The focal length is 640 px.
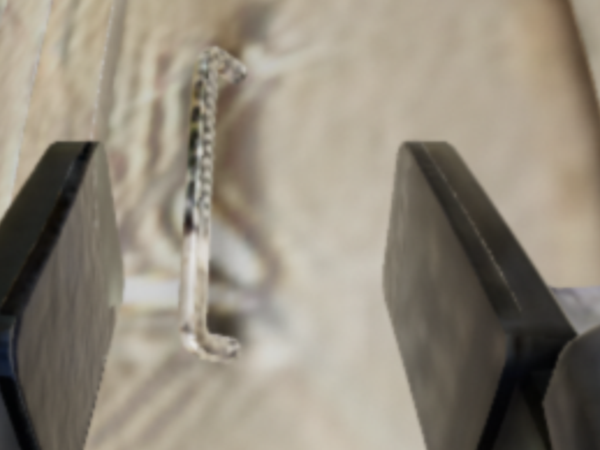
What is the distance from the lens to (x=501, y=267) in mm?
49

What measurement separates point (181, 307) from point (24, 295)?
136mm

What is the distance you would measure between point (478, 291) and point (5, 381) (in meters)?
0.04

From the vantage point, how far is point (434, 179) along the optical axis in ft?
0.20

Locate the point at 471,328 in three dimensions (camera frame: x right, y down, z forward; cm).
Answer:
(1.3, 0.8, 4.9)

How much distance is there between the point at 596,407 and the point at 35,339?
0.124 ft

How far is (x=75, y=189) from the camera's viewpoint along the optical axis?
0.06 m

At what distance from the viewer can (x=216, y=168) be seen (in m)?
0.21

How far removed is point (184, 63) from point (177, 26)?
0.070 ft

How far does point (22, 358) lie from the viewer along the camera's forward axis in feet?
0.14

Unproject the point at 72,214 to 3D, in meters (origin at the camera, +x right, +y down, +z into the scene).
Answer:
(-0.020, -0.001, 0.054)

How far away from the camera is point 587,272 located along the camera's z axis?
0.14 m

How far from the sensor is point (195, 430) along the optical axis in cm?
18.9

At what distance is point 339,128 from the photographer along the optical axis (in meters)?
0.19

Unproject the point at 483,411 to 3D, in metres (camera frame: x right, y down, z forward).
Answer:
(0.014, 0.014, 0.046)

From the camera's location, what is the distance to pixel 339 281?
177 mm
